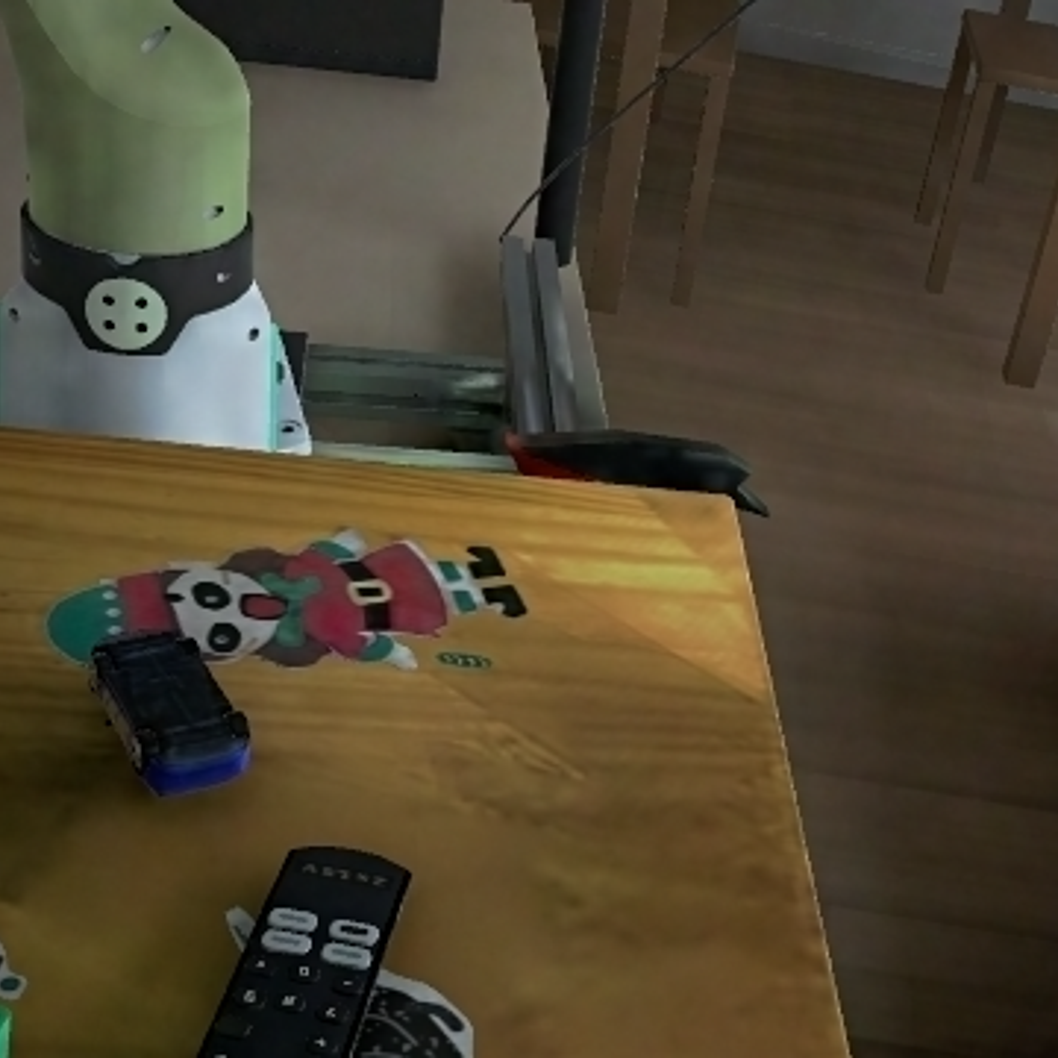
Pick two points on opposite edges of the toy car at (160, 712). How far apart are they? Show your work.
True span ~ 3.3 cm
Edge pixels: (120, 738), (214, 680)
Span in pixels = sqrt((214 - 120)**2 + (738 - 680)**2) = 110 px
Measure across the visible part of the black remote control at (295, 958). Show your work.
True span ~ 3.7 cm
Edge pixels: (246, 941), (376, 986)
Span in pixels = sqrt((376 - 246)**2 + (986 - 941)**2) = 138 px
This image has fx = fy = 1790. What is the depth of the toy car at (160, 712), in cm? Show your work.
Distance from the camera = focal length * true span / span in pixels = 1790 * 3.3 / 110 = 53.7 cm
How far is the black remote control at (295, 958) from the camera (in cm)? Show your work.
Distance from the camera = focal length * true span / span in pixels = 1790 * 3.7 / 138 = 48.0 cm
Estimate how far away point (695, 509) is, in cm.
73.5
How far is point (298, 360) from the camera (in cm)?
112.3
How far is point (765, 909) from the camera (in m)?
0.54
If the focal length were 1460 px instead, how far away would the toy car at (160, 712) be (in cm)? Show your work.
Distance from the camera = focal length * true span / span in pixels = 1460 * 3.3 / 110 = 43.8 cm
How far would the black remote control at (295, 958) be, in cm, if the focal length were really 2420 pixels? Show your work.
Distance from the camera = focal length * true span / span in pixels = 2420 * 3.7 / 138 = 64.9 cm
